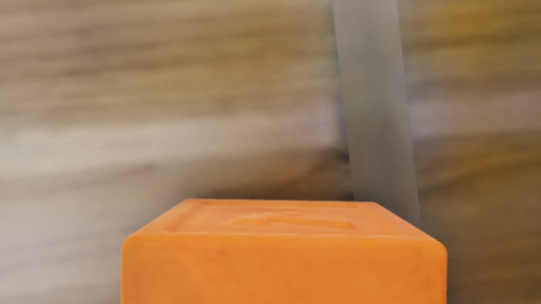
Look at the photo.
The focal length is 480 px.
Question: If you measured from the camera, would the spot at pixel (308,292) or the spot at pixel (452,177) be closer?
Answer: the spot at pixel (308,292)

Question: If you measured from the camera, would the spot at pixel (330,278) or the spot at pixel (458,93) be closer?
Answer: the spot at pixel (330,278)

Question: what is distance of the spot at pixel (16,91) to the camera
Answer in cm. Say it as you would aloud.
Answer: fourteen centimetres

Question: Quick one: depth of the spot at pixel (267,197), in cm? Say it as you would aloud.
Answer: thirteen centimetres

